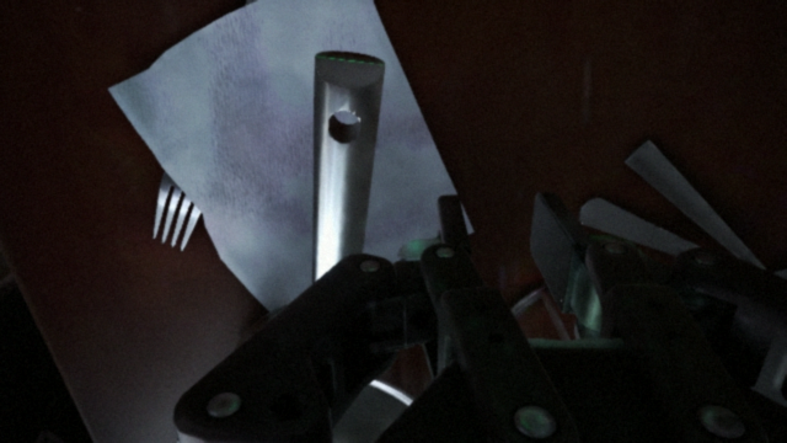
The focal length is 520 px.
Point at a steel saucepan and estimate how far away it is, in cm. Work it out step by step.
Pixel: (353, 163)
Edge pixels: (313, 166), (372, 169)
Span in pixels = √((372 − 313)² + (169 − 166)²) = 59 px
Real span ≈ 2.2 cm
Depth = focal length × real span ÷ span in pixels = 520 × 2.2 ÷ 59 = 19.4 cm
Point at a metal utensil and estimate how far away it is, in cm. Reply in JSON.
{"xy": [649, 236], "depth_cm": 30.9}
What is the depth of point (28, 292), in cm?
33.3
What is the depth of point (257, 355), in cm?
9.2
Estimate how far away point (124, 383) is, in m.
0.366
